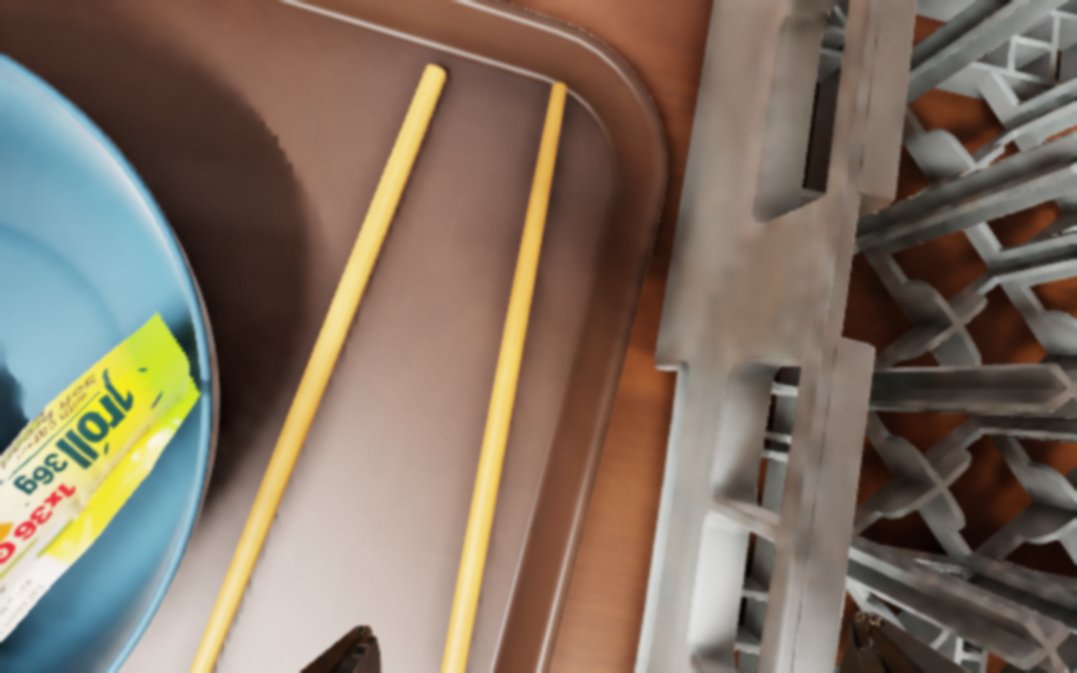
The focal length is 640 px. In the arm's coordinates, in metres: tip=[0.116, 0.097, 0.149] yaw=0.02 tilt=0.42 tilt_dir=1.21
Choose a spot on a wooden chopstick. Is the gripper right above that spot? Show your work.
Wooden chopstick: at (510, 344)
Going straight down, the gripper lands at: (524, 500)
Error right in the picture ≈ -0.003 m
Error up in the picture ≈ 0.052 m
Picture right, in the arm's axes = (cos(yaw), sin(yaw)) = (cos(0.02), sin(0.02)) = (1.000, 0.020)
Picture up, in the arm's axes = (-sin(yaw), cos(yaw)) = (-0.020, 1.000)
Move = error right × picture right + error up × picture up = -0.003 × (1.000, 0.020) + 0.052 × (-0.020, 1.000) = (-0.004, 0.052) m
Target = tip + move = (0.116, 0.097) + (-0.004, 0.052) = (0.112, 0.149) m
Distance to move = √((-0.004)² + 0.052²) = 0.052 m
Lined up (within 0.02 m)? 0.052 ≥ 0.02, so no
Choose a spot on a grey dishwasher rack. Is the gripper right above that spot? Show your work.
Grey dishwasher rack: at (761, 227)
Going straight down, the gripper lands at: (524, 500)
Error right in the picture ≈ 0.058 m
Error up in the picture ≈ 0.076 m
Picture right, in the arm's axes = (cos(yaw), sin(yaw)) = (cos(0.02), sin(0.02)) = (1.000, 0.020)
Picture up, in the arm's axes = (-sin(yaw), cos(yaw)) = (-0.020, 1.000)
Move = error right × picture right + error up × picture up = 0.058 × (1.000, 0.020) + 0.076 × (-0.020, 1.000) = (0.056, 0.077) m
Target = tip + move = (0.116, 0.097) + (0.056, 0.077) = (0.172, 0.174) m
Distance to move = √(0.056² + 0.077²) = 0.095 m
Lined up (within 0.02 m)? 0.095 ≥ 0.02, so no
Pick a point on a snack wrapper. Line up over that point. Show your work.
Snack wrapper: at (150, 381)
Going straight down, the gripper lands at: (524, 500)
Error right in the picture ≈ -0.098 m
Error up in the picture ≈ 0.043 m
Picture right, in the arm's axes = (cos(yaw), sin(yaw)) = (cos(0.02), sin(0.02)) = (1.000, 0.020)
Picture up, in the arm's axes = (-sin(yaw), cos(yaw)) = (-0.020, 1.000)
Move = error right × picture right + error up × picture up = -0.098 × (1.000, 0.020) + 0.043 × (-0.020, 1.000) = (-0.099, 0.041) m
Target = tip + move = (0.116, 0.097) + (-0.099, 0.041) = (0.017, 0.138) m
Distance to move = √((-0.099)² + 0.041²) = 0.107 m
Lined up before moving (within 0.02 m)? 0.107 ≥ 0.02, so no
